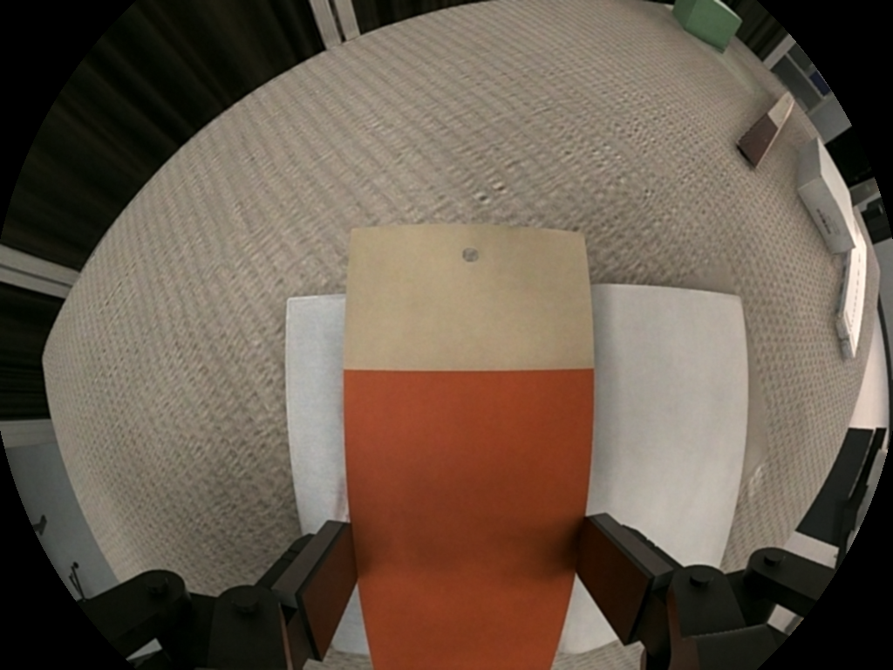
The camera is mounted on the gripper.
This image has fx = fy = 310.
Query: The dark red folding fan is the target. How far do I shift sideways and vertically to align in cm?
Result: 25.9 cm to the right, then 23.6 cm up
Query: If the end effector travels 7 cm straight along where it's pointed, does it stop short of the dark red folding fan?
Result: nope
